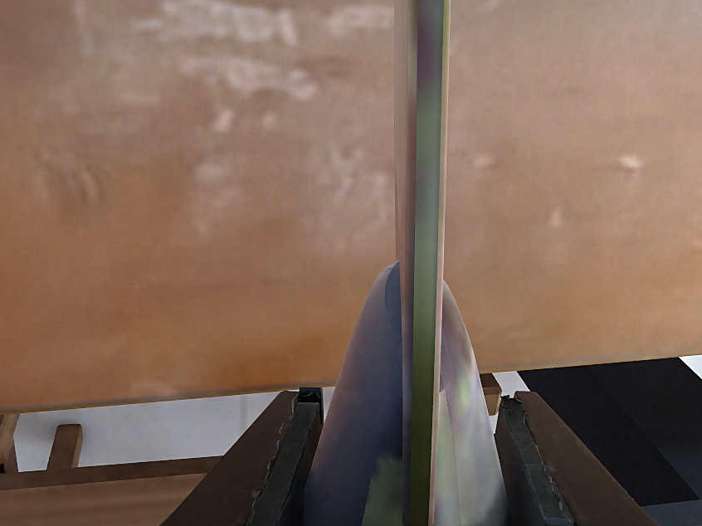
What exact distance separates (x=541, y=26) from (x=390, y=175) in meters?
0.056

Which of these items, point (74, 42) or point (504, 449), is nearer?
point (504, 449)

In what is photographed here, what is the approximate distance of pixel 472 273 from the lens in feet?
0.763

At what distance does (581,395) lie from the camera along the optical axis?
0.421 meters

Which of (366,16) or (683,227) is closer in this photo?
(366,16)

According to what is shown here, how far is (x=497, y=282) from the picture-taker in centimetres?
23.6

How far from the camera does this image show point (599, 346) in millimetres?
254

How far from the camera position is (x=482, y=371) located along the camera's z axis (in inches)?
9.79

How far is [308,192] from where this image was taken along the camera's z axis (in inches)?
8.34

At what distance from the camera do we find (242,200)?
0.209 m

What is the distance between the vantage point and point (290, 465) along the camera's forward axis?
76 millimetres

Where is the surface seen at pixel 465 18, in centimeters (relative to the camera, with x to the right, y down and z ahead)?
(2.9, -6.3, 20.0)

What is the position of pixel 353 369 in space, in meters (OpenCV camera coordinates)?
(0.000, 0.009, 0.063)

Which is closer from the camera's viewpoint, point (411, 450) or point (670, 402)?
point (411, 450)

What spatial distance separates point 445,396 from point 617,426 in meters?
0.359

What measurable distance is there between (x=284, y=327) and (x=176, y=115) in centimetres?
6.8

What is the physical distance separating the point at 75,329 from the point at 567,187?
0.474ft

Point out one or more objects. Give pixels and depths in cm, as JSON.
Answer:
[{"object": "dark cleaver", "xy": [375, 488], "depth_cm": 5.9}]
